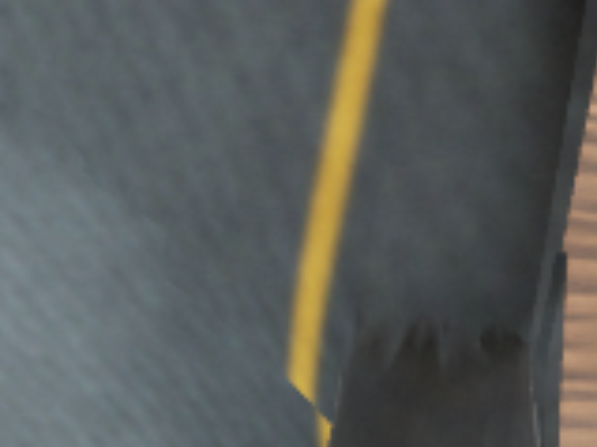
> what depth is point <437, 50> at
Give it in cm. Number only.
8
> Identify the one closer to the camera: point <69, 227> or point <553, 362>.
point <553, 362>
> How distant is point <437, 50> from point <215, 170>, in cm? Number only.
2
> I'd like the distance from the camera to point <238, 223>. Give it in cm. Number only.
9
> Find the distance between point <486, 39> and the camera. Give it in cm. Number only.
8
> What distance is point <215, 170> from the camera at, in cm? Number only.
9
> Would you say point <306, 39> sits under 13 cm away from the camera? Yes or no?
yes
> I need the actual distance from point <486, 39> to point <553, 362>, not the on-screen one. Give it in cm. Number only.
2
